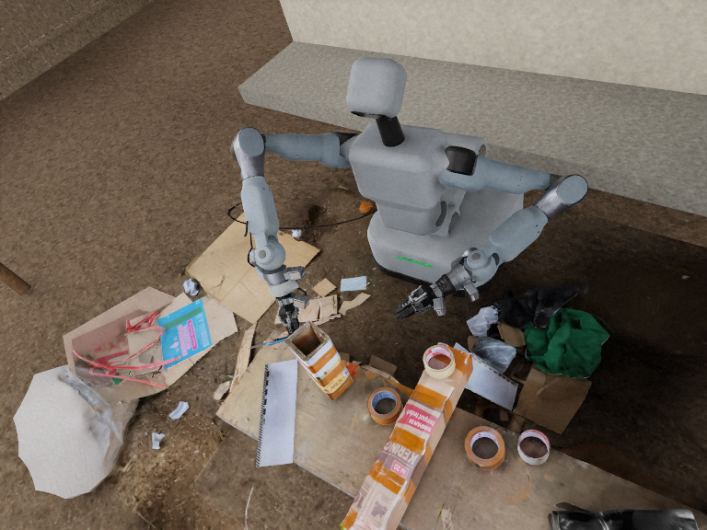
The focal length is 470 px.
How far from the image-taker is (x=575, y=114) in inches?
94.17

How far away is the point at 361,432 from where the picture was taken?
1.458m

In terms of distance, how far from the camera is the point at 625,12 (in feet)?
7.231

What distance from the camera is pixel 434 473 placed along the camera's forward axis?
133.3 cm

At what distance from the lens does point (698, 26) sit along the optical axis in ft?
6.807

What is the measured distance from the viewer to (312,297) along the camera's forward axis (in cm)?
220.7

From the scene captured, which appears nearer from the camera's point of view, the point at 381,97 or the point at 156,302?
the point at 381,97

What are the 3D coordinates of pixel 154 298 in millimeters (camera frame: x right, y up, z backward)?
(-1045, -176, -2473)

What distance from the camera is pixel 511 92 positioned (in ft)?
8.644

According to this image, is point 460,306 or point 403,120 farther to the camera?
point 403,120

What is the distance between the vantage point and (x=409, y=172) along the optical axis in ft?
4.798

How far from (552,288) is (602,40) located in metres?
1.368

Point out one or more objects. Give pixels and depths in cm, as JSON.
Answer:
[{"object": "flattened printed carton", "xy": [98, 344], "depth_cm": 227.0}, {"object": "brown cardboard", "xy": [546, 396], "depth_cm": 165.4}, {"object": "off-white sheet", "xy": [52, 426], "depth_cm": 191.4}, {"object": "green cloth", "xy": [564, 348], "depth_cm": 172.0}, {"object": "long taped cardboard parcel", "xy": [444, 394], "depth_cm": 135.3}, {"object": "grey plastic bag", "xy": [482, 348], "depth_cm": 175.3}]

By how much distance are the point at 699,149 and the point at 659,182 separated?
0.263 m

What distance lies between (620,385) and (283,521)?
1243 mm

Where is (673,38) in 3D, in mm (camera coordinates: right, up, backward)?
(1468, 1041, -2164)

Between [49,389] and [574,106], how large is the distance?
9.389 ft

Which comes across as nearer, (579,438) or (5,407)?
(579,438)
